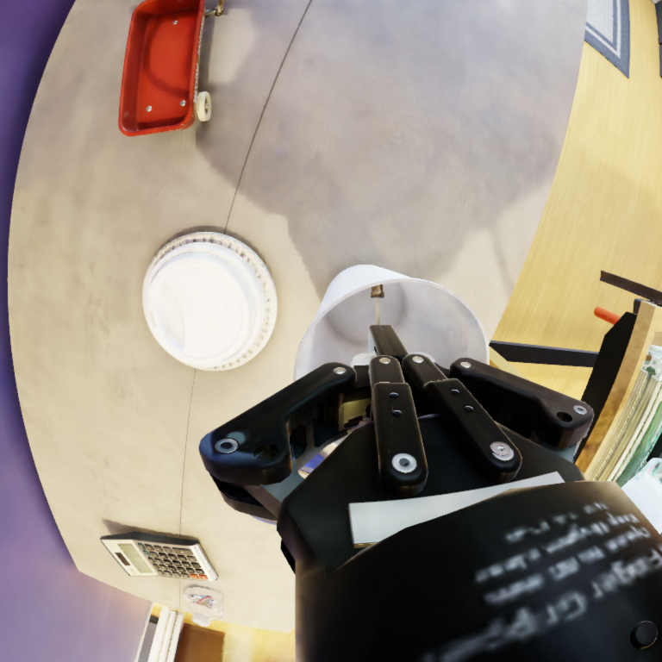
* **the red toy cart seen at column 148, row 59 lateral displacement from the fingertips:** Left: 14 centimetres
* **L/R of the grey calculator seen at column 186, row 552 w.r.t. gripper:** Left
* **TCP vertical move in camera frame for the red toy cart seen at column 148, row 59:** Up
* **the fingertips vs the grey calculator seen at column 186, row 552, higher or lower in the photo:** Higher
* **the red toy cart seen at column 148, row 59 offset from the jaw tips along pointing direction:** 5 centimetres
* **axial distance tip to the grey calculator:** 5 centimetres
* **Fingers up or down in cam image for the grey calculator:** Down
